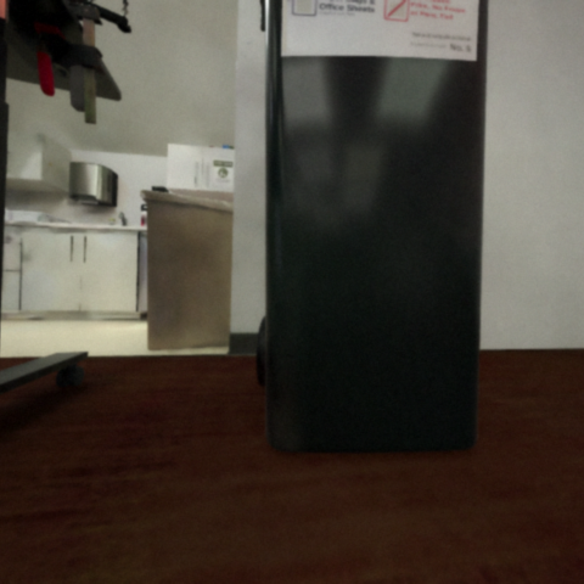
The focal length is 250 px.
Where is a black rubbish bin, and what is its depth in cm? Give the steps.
Position in the image: (353, 301)
Edges: (265, 225), (482, 228)
Span in the image = sqrt((482 - 265)^2 + (228 - 225)^2) = 217 px
Real span: about 34.8 cm
Distance from the camera = focal length * real span / span in the image = 250 * 34.8 / 217 = 40.1 cm
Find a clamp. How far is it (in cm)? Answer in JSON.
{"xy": [79, 85], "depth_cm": 53.0}
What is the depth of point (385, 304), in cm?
39.2
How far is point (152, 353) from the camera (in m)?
1.036
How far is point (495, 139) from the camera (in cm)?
119.8
